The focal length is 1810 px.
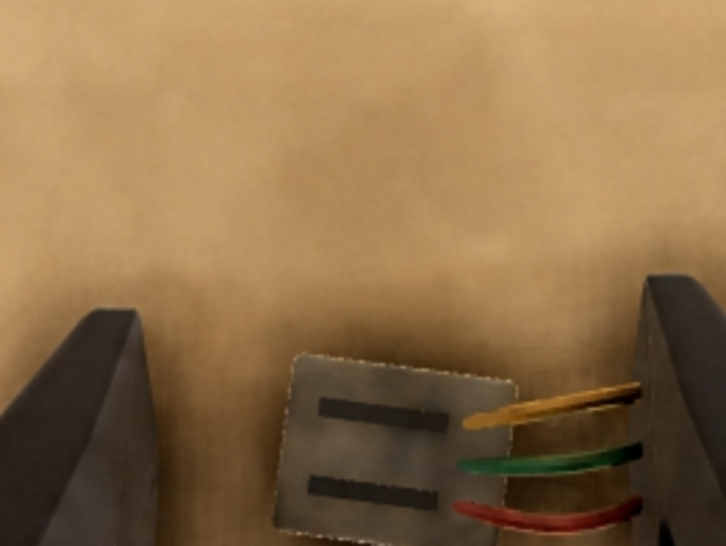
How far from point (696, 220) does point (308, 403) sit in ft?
0.098

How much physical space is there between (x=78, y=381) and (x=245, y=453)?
0.074ft

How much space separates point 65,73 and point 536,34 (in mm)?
32

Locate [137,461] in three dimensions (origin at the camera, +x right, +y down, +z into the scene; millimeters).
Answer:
(-14, 12, 112)

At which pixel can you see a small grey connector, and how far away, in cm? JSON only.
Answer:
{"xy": [408, 483], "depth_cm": 11.1}

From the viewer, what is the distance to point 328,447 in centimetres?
11.1

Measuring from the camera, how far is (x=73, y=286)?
0.404 ft

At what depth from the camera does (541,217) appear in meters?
0.122

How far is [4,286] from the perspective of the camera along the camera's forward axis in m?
0.123

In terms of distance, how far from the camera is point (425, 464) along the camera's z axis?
0.364ft

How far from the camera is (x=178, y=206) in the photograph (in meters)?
0.123

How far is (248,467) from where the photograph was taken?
12.2 centimetres

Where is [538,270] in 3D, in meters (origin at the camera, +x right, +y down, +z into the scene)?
(0.012, 0.000, 0.122)

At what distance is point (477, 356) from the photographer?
0.121 m
